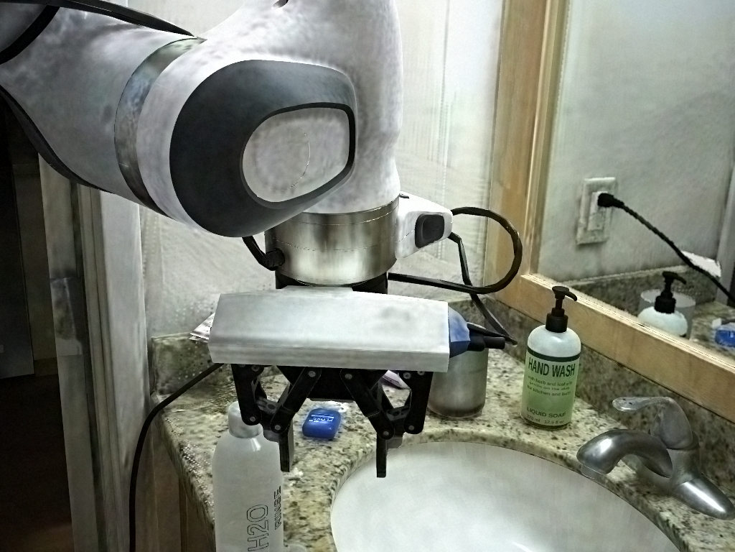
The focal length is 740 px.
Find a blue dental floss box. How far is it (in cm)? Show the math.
Pixel: (321, 422)
Endpoints: (305, 421), (339, 425)
Apparent span = sqrt((339 - 305)^2 + (425 - 421)^2) = 34 px
Real span: about 4.4 cm
Distance = focal length * real span / apparent span = 740 * 4.4 / 34 = 95.8 cm
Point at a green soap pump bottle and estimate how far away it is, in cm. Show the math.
Pixel: (539, 410)
Endpoints: (543, 428), (555, 332)
Apparent span = sqrt((555 - 543)^2 + (428 - 332)^2) = 97 px
Real span: about 12.8 cm
Distance = focal length * real span / apparent span = 740 * 12.8 / 97 = 97.6 cm
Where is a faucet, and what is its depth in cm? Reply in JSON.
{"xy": [677, 435], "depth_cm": 81.0}
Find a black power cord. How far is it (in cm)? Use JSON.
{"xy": [202, 376], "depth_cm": 97.0}
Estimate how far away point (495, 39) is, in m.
1.115
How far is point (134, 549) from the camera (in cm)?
100.2
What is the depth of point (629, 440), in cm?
78.5
